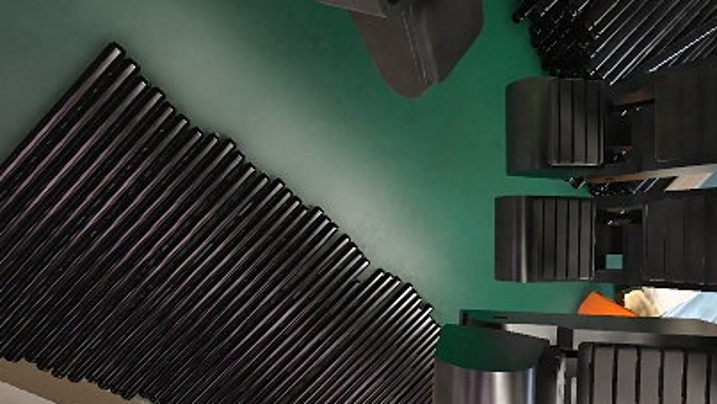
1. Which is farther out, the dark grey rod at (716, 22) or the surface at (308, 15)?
The dark grey rod at (716, 22)
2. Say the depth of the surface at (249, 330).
Around 10.8 inches
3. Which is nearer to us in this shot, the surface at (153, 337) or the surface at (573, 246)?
The surface at (573, 246)
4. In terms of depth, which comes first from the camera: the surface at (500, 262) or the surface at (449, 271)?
The surface at (500, 262)
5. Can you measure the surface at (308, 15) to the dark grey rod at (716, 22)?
Around 11.6 inches
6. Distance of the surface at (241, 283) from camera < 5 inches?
No
